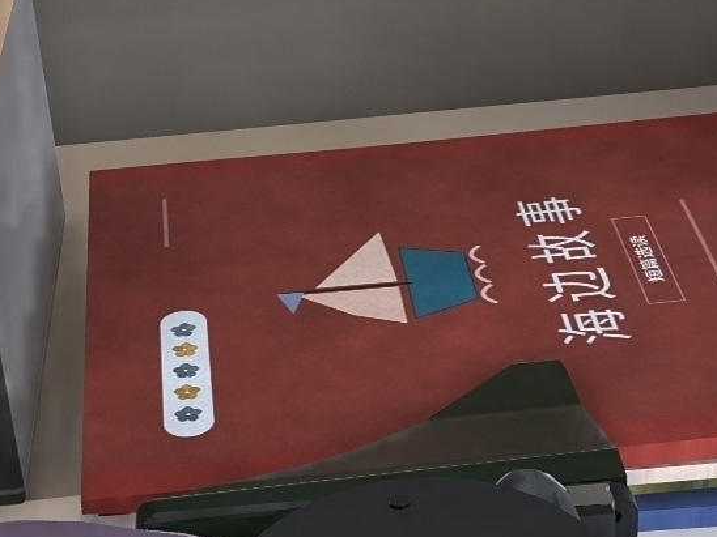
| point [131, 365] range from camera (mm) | 485 |
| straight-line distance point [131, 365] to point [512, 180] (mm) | 135 |
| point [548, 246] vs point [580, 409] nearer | point [580, 409] |
